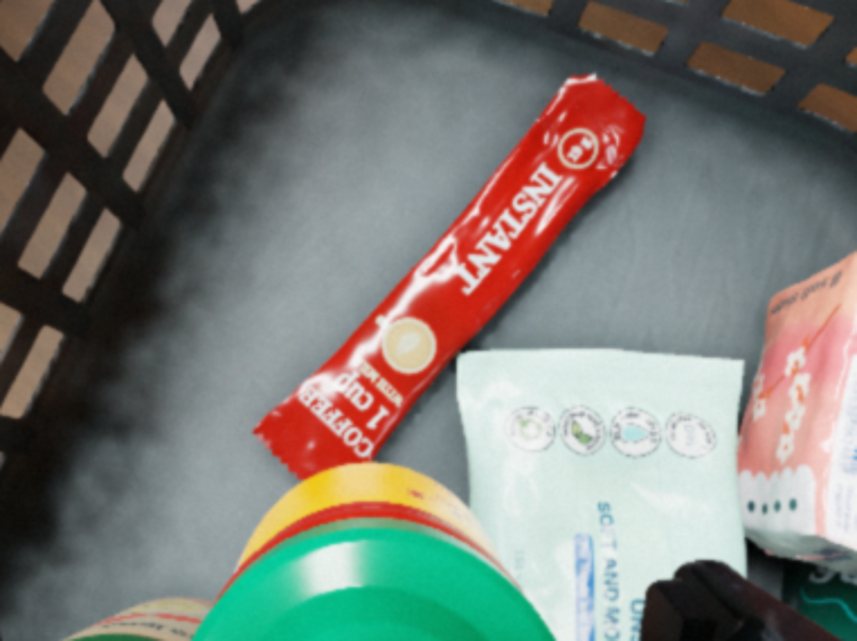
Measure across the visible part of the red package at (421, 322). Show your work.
True size ≈ 15.4 cm
Opposite edges: (288, 472), (624, 97)
Size in the image = √((624 - 288)² + (472 - 97)²) = 504 px
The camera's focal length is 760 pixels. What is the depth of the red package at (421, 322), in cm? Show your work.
Depth = focal length × true size / size in the image = 760 × 15.4 / 504 = 23.2 cm
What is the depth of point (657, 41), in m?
0.290
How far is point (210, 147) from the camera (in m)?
0.250
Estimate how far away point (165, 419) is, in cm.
23.3
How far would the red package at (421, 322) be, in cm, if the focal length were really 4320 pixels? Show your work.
Depth = focal length × true size / size in the image = 4320 × 15.4 / 504 = 132.0 cm
